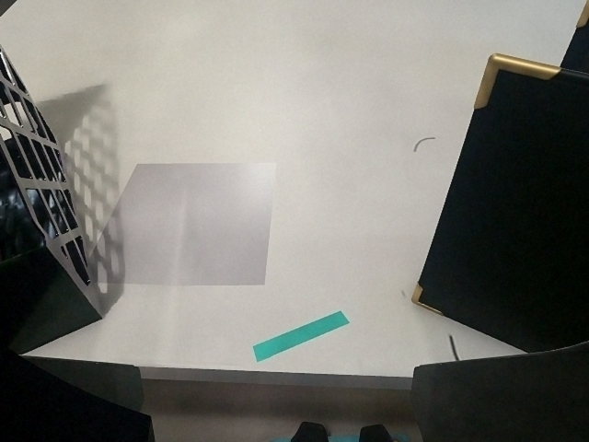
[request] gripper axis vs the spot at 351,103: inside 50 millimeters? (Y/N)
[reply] N
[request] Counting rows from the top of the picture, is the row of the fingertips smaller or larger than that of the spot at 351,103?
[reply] larger
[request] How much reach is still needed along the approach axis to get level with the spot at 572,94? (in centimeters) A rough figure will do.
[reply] 9 centimeters
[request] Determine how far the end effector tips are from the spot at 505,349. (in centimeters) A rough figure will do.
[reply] 26 centimeters
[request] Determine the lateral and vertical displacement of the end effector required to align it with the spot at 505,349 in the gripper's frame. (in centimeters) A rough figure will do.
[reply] 16 centimeters right, 12 centimeters down
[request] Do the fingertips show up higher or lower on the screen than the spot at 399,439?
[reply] higher
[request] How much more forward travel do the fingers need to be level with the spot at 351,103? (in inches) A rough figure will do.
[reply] 17 inches
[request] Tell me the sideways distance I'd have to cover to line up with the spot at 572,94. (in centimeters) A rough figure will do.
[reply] 12 centimeters right
